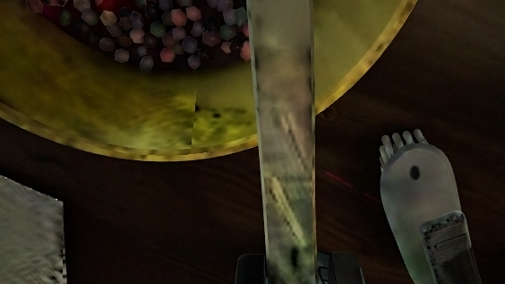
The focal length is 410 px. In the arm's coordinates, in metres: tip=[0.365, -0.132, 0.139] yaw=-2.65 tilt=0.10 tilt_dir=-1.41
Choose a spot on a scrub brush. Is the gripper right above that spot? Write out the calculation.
Scrub brush: at (427, 176)
Going straight down, the gripper lands at: (285, 115)
Gap right in the image ~ 0.067 m
Gap up in the image ~ -0.021 m
Image right, in the arm's axes = (cos(yaw), sin(yaw)) = (cos(-2.65), sin(-2.65)) = (-0.882, -0.472)
Image up, in the arm's axes = (-sin(yaw), cos(yaw)) = (0.472, -0.882)
Move = gap right * image right + gap up * image up = 0.067 * (-0.882, -0.472) + (-0.021) * (0.472, -0.882) = (-0.069, -0.013) m
Target = tip + move = (0.365, -0.132) + (-0.069, -0.013) = (0.296, -0.145) m
Distance to move = sqrt((-0.069)**2 + (-0.013)**2) = 0.070 m
Lined up (within 0.02 m)? 0.070 >= 0.02, so no
